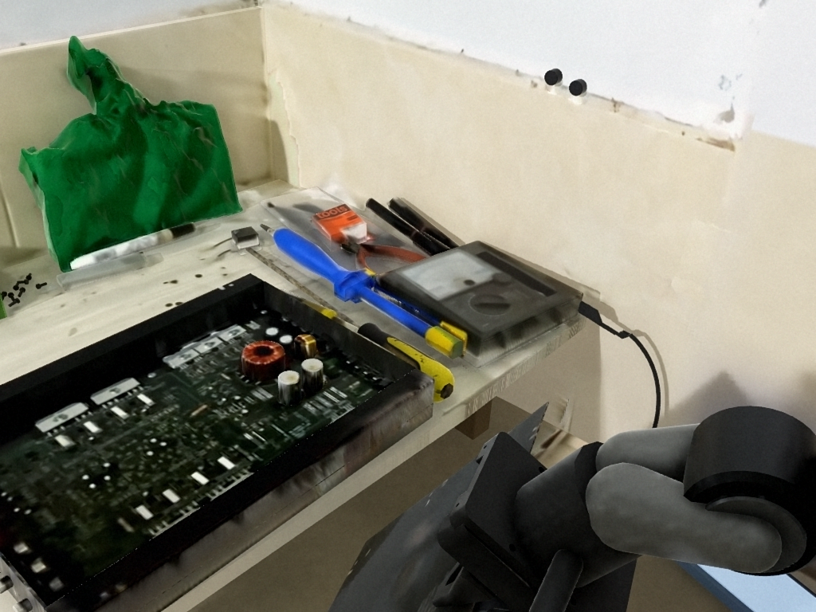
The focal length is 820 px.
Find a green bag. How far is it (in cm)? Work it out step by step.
Location: (189, 170)
Endpoints: (19, 171), (212, 104)
Span in pixels = √((212 - 19)² + (171 - 104)²) = 204 px
Physical span ≈ 23.2 cm
Distance from the camera = focal length × physical span / span in pixels = 820 × 23.2 / 204 = 93.3 cm
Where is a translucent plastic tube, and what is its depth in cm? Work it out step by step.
Location: (68, 280)
Endpoints: (58, 283), (146, 259)
Span in pixels = √((146 - 58)² + (283 - 259)²) = 91 px
Physical span ≈ 9.4 cm
Distance from the camera = focal length × physical span / span in pixels = 820 × 9.4 / 91 = 84.7 cm
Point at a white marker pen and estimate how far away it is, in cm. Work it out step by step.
Location: (134, 249)
Endpoints: (70, 265), (196, 227)
Span in pixels = √((196 - 70)² + (265 - 227)²) = 132 px
Physical span ≈ 14.8 cm
Distance from the camera = focal length × physical span / span in pixels = 820 × 14.8 / 132 = 91.9 cm
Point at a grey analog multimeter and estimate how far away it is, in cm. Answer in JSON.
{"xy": [482, 306], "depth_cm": 80.2}
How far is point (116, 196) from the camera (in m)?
0.911
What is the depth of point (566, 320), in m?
0.842
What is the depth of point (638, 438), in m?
0.383
